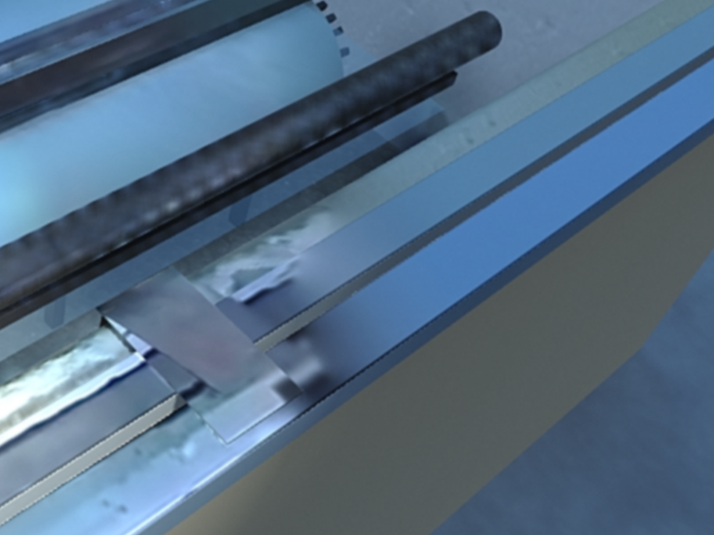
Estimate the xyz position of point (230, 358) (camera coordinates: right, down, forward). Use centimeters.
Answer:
(-12.3, 8.8, 105.0)

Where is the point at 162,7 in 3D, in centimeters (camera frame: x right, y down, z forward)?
(-36.4, -48.8, 201.9)

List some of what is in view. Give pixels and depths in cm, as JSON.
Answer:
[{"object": "flat grey strip", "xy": [236, 387], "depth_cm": 102.8}, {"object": "brown pipe", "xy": [250, 146], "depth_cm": 169.3}]

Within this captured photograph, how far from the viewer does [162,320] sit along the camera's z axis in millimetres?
1059

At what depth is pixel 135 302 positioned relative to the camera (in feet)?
3.50

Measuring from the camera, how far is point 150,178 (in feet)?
5.21

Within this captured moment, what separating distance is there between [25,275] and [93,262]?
141 millimetres

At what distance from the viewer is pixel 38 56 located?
1.84 m

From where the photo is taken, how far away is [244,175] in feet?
5.56

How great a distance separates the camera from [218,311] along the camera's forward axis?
1.09 metres

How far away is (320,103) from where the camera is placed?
1.80m

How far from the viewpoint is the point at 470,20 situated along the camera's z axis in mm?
2070
